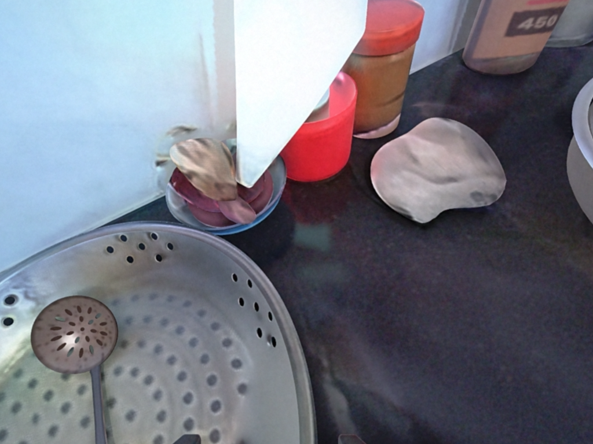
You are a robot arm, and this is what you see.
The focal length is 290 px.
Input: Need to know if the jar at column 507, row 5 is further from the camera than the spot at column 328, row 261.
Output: yes
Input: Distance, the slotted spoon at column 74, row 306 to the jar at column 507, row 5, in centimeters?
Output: About 52.3 centimeters apart.
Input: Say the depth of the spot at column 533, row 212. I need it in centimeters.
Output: Depth: 27.5 centimeters.
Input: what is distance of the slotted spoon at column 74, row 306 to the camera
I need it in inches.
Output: Close to 8.8 inches.
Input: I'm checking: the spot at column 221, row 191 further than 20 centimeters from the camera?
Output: yes
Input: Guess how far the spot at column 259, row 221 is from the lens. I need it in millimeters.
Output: Depth: 261 millimeters.
